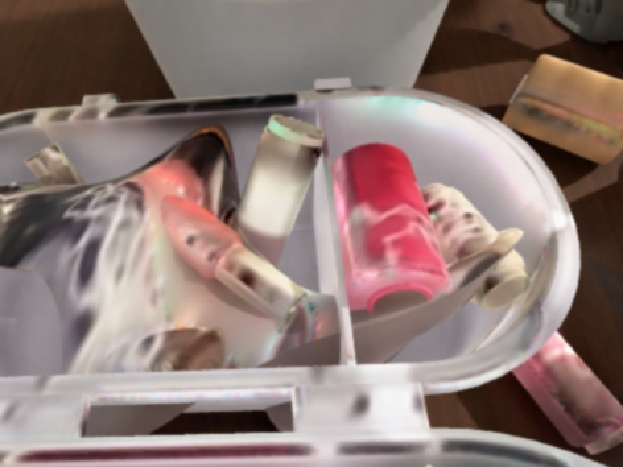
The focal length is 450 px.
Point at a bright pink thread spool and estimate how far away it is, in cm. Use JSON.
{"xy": [374, 201], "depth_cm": 11.8}
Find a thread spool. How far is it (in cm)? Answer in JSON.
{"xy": [264, 227], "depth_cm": 14.1}
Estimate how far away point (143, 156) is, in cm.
16.4
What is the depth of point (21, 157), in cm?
16.1
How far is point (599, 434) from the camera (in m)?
0.135
